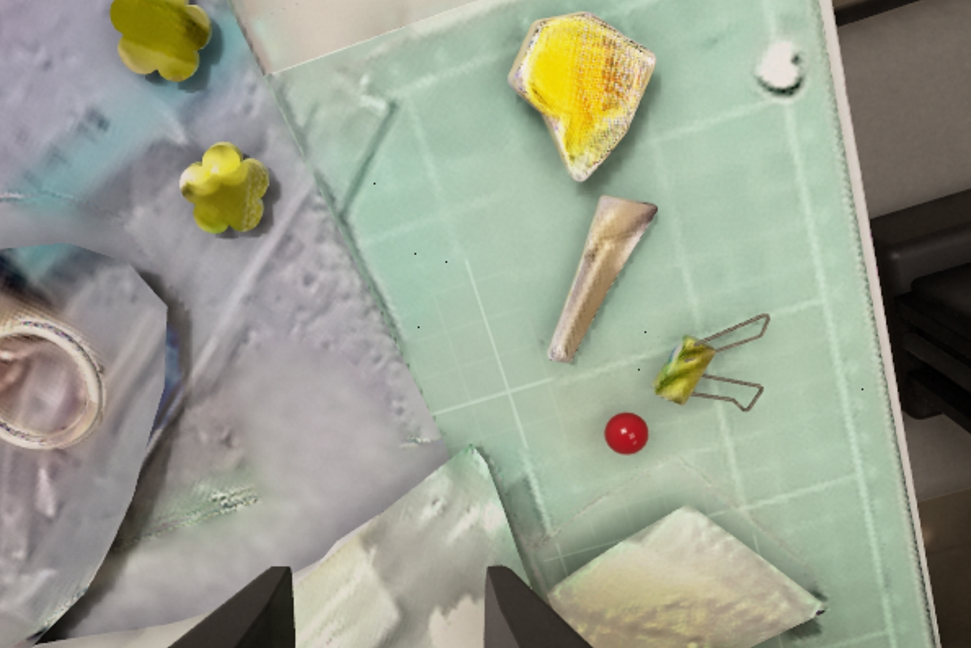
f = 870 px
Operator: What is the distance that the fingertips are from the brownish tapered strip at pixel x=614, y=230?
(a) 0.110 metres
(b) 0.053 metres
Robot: (a) 0.110 metres
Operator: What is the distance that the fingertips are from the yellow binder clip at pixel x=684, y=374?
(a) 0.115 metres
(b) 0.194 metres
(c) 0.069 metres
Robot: (a) 0.115 metres
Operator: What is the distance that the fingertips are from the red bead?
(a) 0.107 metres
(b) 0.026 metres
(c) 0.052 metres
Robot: (a) 0.107 metres
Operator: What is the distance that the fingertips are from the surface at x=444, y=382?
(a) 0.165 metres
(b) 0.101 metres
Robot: (b) 0.101 metres
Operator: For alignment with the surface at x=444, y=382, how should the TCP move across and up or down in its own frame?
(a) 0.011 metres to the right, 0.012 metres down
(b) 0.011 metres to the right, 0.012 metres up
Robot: (a) 0.011 metres to the right, 0.012 metres down
